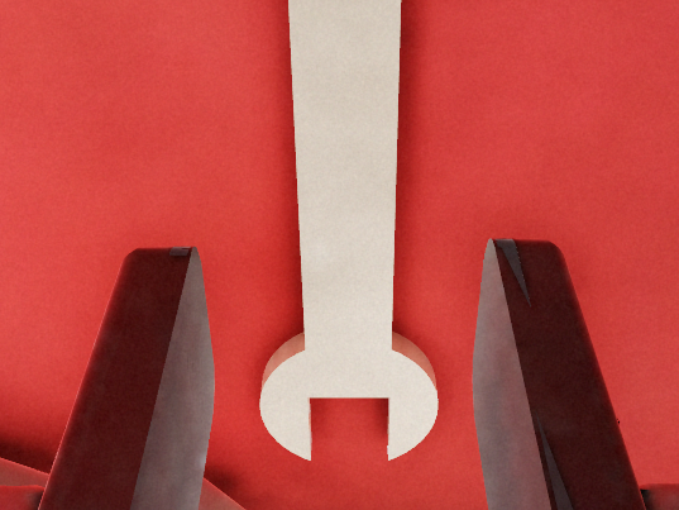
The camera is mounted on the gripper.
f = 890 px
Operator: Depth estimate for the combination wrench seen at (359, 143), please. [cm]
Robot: Around 9.6 centimeters.
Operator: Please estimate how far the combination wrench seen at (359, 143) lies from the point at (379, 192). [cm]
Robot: approx 0.7 centimeters
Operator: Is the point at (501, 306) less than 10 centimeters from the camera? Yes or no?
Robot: Yes.
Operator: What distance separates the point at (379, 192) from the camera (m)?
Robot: Depth: 0.100 meters.
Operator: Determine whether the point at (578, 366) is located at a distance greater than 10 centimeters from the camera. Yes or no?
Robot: No.
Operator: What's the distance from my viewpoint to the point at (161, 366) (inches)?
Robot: 2.8 inches.
